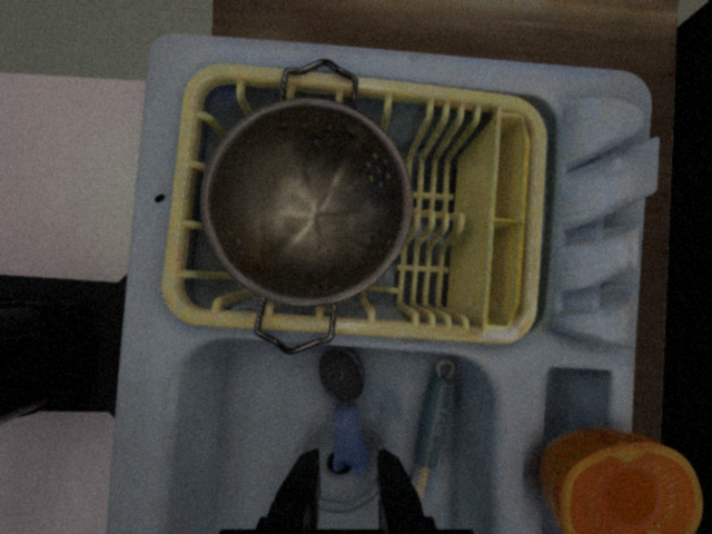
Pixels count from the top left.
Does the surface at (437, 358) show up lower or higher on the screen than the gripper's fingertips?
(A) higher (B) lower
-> A
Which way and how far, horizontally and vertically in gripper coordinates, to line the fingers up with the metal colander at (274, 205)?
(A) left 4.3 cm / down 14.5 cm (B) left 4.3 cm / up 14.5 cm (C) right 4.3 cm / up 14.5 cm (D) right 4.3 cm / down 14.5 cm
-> B
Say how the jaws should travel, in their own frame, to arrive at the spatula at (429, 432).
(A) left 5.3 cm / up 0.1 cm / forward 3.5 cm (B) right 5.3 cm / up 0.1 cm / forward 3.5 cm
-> B
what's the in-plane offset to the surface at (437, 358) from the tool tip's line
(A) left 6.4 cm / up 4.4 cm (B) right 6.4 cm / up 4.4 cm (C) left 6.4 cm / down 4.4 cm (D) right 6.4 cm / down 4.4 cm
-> B
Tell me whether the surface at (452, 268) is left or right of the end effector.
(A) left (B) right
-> B
